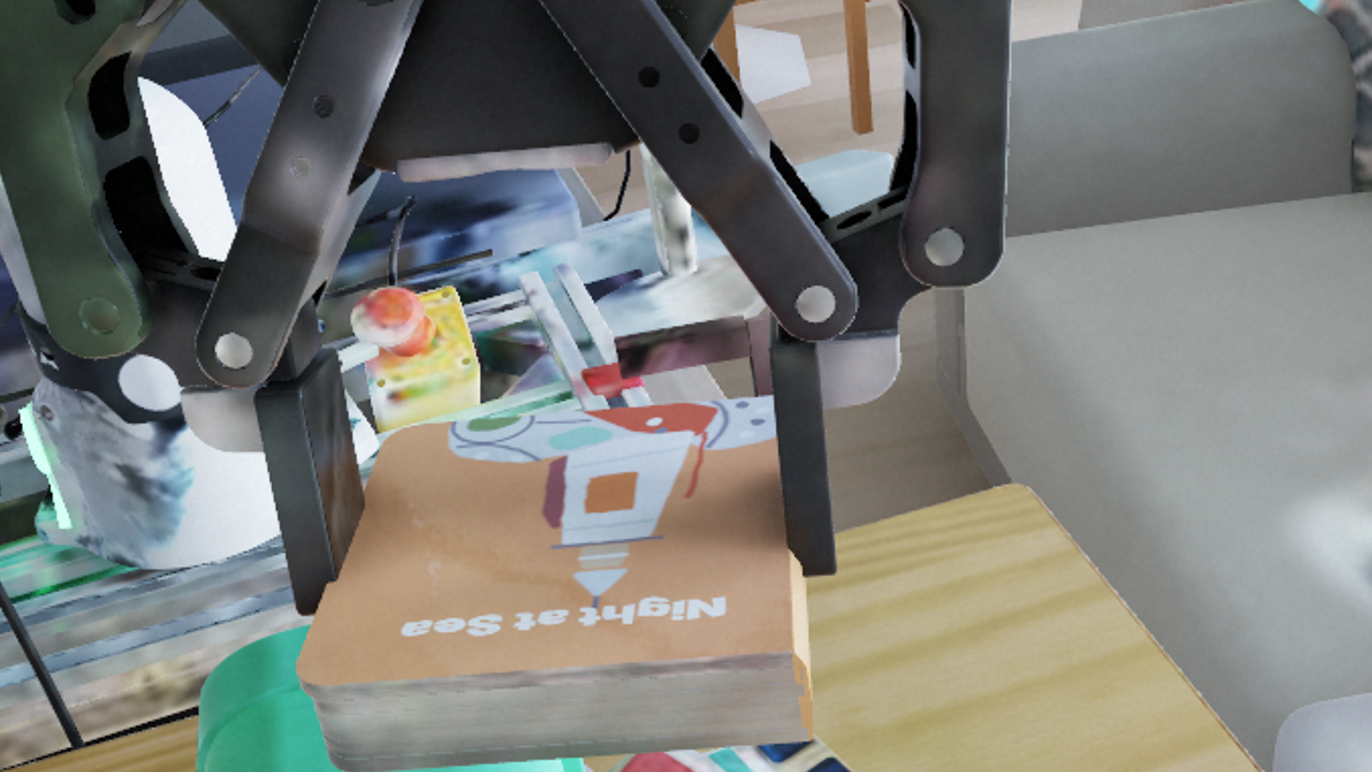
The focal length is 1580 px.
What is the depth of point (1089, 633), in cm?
42.2
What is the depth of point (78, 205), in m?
0.22
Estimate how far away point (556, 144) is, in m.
0.22
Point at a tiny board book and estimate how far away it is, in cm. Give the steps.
Position in the image: (592, 594)
Opposite edges: (320, 602), (802, 567)
Apparent span = sqrt((802 - 320)**2 + (602 - 567)**2) = 483 px
True span ~ 7.2 cm
Distance from the camera = focal length * true span / apparent span = 1580 * 7.2 / 483 = 23.6 cm
